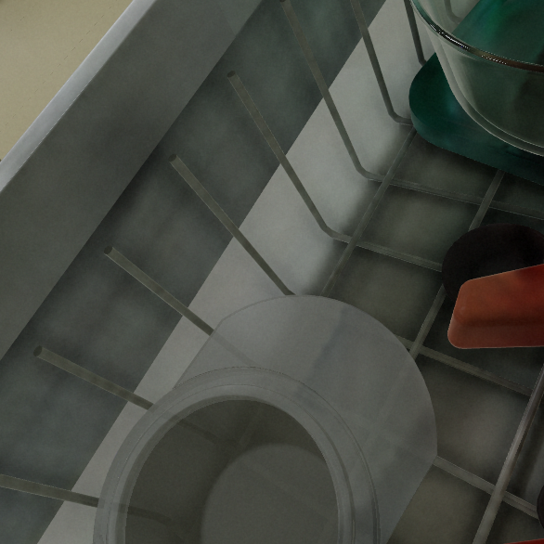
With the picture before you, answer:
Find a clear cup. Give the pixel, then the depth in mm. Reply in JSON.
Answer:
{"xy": [251, 431], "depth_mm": 196}

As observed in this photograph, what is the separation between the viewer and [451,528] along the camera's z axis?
178mm

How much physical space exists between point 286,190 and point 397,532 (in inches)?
6.51

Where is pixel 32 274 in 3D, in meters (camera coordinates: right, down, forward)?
(-0.065, 0.000, 0.139)

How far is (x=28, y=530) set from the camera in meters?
0.182

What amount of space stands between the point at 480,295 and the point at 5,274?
127mm

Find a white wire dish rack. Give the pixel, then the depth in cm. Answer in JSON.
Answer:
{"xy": [36, 317], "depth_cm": 16.0}

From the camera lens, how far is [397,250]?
0.235 metres

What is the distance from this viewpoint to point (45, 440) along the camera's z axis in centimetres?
17.7

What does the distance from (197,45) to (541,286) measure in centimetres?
12.2

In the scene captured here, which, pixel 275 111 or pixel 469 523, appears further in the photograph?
pixel 275 111

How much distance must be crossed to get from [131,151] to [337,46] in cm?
13.5

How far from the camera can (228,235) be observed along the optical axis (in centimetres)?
22.2

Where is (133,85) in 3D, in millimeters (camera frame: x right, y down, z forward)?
(-40, -53, 146)

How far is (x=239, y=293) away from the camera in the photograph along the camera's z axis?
0.836 feet

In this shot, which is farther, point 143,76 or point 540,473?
point 540,473

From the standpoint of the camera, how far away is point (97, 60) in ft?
0.460

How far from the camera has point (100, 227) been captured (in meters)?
0.170
